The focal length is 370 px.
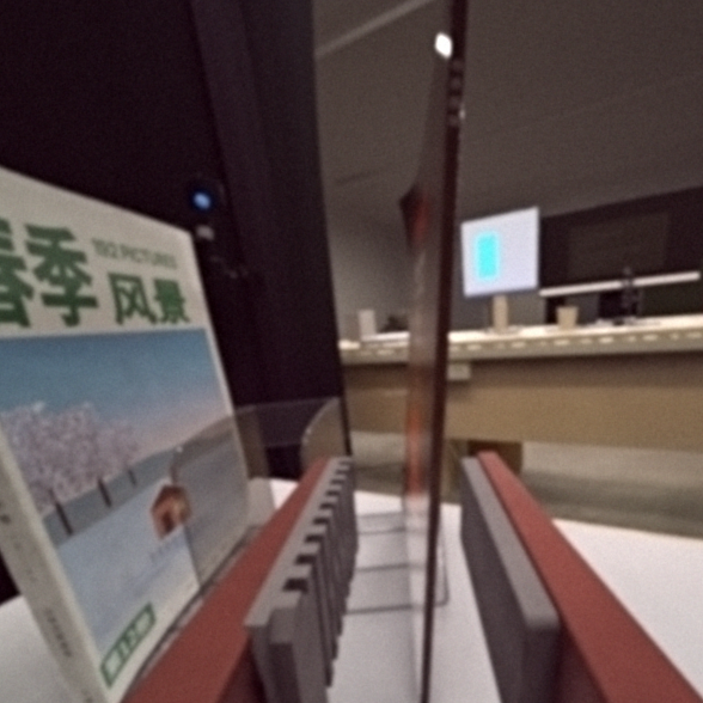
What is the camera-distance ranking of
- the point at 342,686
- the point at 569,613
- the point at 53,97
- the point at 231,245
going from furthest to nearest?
the point at 231,245
the point at 53,97
the point at 342,686
the point at 569,613

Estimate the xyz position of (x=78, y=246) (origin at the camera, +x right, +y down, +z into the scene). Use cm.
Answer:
(-13.8, -4.4, 24.8)

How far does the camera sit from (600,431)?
1.22 meters

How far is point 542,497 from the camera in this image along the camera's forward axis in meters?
1.51

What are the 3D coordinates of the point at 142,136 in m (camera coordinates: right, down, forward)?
(-0.567, -0.564, 1.417)

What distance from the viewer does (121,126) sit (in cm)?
135.3

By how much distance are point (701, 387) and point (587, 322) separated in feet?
1.81

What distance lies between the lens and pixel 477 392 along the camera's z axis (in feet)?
4.90

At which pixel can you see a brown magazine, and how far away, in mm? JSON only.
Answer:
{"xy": [446, 199], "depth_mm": 125}

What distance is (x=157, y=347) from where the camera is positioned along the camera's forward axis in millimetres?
285

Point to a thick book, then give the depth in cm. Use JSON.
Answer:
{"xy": [74, 494], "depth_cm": 19.9}

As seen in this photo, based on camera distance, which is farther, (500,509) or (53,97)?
(53,97)

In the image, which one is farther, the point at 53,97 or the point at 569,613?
the point at 53,97

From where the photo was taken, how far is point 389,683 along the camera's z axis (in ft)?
0.52

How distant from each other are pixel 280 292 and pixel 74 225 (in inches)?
51.19

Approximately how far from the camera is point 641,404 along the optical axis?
1139 millimetres

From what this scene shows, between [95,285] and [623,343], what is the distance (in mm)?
1377

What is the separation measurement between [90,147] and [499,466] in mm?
1467

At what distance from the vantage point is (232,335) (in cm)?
156.3
